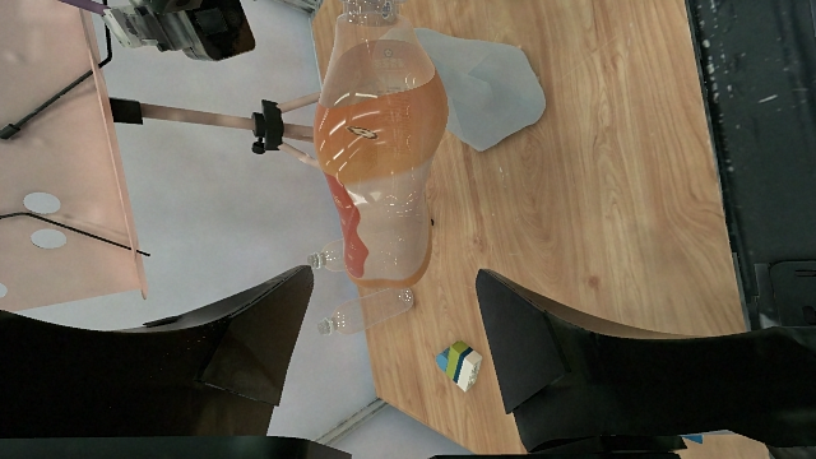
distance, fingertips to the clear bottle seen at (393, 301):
43 cm
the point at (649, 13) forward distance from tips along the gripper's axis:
26 cm
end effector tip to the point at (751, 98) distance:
35 cm
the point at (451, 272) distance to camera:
51 cm
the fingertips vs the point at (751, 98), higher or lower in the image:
lower
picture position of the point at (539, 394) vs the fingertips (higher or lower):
lower
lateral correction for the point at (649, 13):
right
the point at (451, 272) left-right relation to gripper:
right
